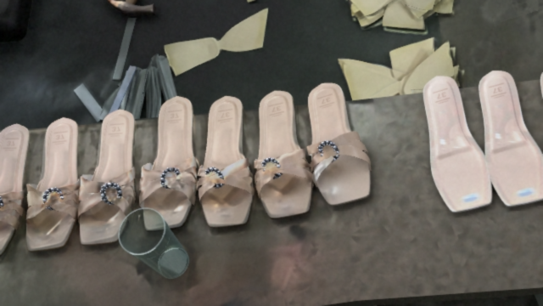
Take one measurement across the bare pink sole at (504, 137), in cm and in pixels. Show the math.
True span ≈ 7.3 cm
Endpoints: (484, 140), (531, 135)
Apparent span = sqrt((531 - 484)^2 + (140 - 135)^2) = 47 px
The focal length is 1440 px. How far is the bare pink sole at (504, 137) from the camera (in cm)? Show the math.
Depth = focal length * true span / apparent span = 1440 * 7.3 / 47 = 223.7 cm
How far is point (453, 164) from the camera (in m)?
2.277
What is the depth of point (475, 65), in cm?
257.0
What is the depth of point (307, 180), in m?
2.342
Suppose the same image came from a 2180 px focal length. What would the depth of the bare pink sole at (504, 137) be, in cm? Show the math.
Depth = focal length * true span / apparent span = 2180 * 7.3 / 47 = 338.6 cm
